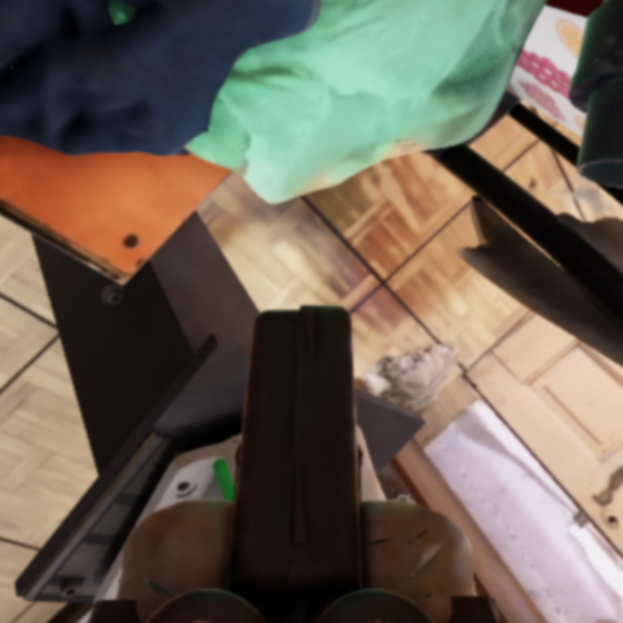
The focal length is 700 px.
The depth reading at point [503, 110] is 68.3 cm.
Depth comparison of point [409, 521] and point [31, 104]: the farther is point [31, 104].
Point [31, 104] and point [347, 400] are 23.3 cm apart.
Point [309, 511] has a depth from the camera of 6.9 cm.
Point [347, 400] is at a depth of 7.9 cm.
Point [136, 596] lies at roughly 6.8 cm from the camera.
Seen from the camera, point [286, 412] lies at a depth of 7.9 cm.
